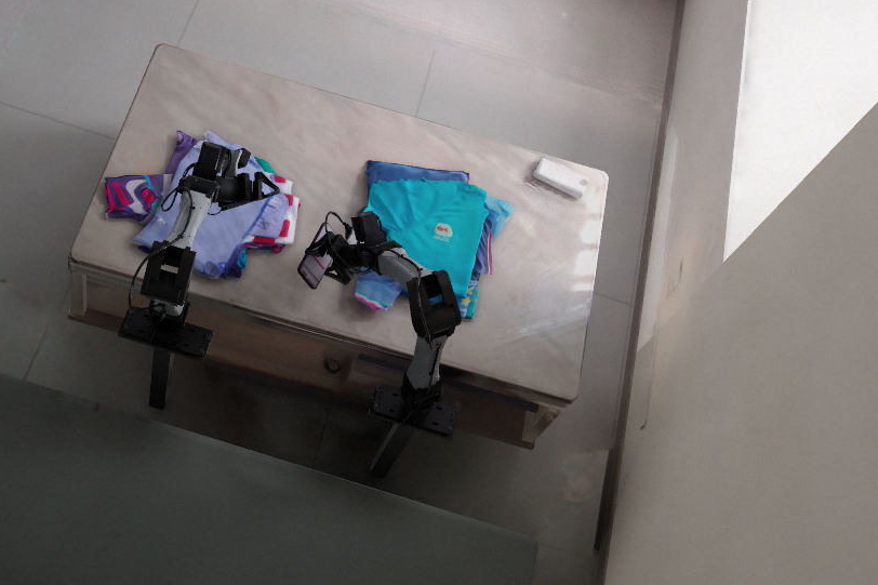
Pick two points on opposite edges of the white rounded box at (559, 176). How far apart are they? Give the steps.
Real size ≈ 14.5 cm
Edges: (537, 165), (584, 189)
Size in the image = √((584 - 537)² + (189 - 165)²) = 53 px
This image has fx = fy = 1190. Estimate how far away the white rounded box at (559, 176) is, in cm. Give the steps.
Distance from the camera = focal length × real size / size in the image = 1190 × 14.5 / 53 = 325.6 cm
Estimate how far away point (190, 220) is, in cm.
253.8
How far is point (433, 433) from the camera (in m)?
2.843
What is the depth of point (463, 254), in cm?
306.8
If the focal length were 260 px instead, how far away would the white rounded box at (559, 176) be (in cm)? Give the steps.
Distance from the camera = focal length × real size / size in the image = 260 × 14.5 / 53 = 71.1 cm
